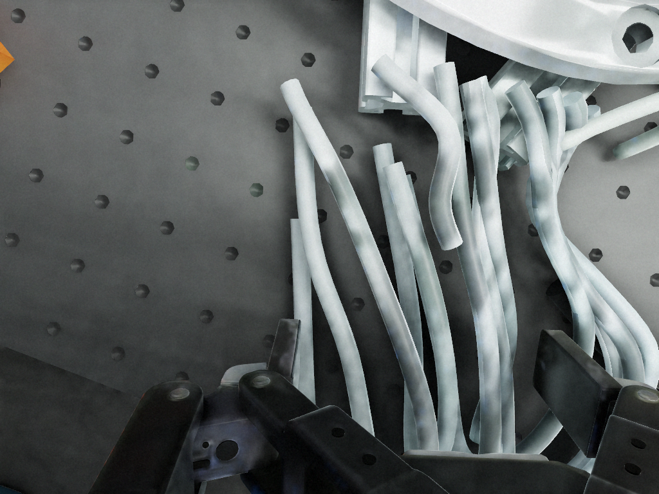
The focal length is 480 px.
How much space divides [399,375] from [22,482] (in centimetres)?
15.9

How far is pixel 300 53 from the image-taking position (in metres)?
0.18

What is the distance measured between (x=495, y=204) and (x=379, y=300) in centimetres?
4.7

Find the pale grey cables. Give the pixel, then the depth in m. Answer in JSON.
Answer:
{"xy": [401, 208], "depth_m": 0.153}

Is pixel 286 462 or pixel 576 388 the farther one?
pixel 576 388

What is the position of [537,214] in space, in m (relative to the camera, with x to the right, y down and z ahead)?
(0.066, -0.010, 0.154)

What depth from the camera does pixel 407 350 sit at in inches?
5.88

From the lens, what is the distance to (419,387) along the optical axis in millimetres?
149

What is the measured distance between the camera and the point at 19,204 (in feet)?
0.58

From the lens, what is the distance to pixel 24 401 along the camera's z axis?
195 mm

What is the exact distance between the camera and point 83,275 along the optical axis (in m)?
0.18

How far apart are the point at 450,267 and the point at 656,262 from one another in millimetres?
78

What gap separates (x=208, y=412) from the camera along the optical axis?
0.11 m

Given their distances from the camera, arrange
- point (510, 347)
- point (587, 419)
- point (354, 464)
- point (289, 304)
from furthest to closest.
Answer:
point (289, 304), point (510, 347), point (587, 419), point (354, 464)

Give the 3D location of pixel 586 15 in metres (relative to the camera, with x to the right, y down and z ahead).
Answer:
(0.071, -0.064, 0.134)

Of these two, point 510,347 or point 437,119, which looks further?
point 510,347

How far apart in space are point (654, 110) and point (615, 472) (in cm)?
10.7

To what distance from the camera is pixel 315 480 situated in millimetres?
96
